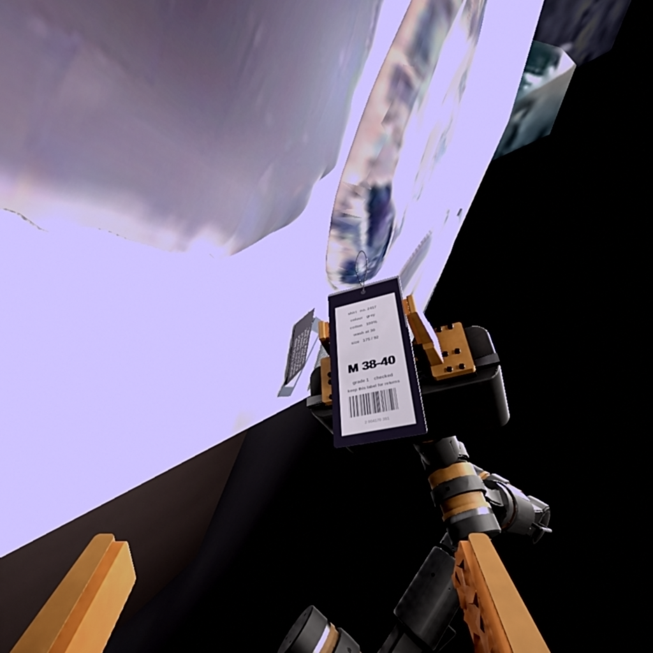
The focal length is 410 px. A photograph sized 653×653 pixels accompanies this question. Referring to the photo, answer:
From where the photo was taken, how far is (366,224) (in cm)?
46.1

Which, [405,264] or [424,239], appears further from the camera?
[424,239]

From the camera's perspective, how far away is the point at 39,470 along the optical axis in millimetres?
221

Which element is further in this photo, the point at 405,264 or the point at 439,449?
the point at 405,264

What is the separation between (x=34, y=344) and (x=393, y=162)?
377 millimetres

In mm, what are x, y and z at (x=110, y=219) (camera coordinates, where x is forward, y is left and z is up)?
(192, 102, 50)

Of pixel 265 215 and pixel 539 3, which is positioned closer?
pixel 265 215

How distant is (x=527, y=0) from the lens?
110.4cm

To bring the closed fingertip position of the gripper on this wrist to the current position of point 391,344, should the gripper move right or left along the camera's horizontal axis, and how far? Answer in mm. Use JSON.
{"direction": "right", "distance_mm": 45}

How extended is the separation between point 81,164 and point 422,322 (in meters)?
0.185

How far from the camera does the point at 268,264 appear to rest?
36.5cm

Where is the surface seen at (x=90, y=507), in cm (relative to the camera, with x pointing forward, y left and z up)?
(27.6, 16.0, -12.3)

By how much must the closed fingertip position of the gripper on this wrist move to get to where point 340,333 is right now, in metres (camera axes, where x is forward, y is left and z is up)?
(0.155, -0.016, 0.048)

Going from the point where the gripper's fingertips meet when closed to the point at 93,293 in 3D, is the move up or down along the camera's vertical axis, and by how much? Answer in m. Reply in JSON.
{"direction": "up", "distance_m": 0.069}

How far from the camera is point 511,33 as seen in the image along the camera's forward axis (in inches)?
42.82

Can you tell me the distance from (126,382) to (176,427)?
9.5cm

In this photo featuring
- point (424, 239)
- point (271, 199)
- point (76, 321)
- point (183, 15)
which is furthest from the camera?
point (424, 239)

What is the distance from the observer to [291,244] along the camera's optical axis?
1.285 ft

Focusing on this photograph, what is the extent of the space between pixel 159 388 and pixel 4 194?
0.561 ft

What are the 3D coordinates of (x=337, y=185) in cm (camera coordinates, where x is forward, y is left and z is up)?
(43.3, -1.1, 15.0)

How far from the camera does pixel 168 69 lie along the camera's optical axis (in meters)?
0.177

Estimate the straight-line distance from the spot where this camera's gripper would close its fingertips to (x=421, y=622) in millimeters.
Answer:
639

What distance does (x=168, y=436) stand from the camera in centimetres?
33.0

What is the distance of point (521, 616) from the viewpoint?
2.89 inches

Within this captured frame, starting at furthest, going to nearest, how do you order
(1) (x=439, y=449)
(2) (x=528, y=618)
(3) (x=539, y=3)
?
(3) (x=539, y=3), (1) (x=439, y=449), (2) (x=528, y=618)

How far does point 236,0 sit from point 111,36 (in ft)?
0.252
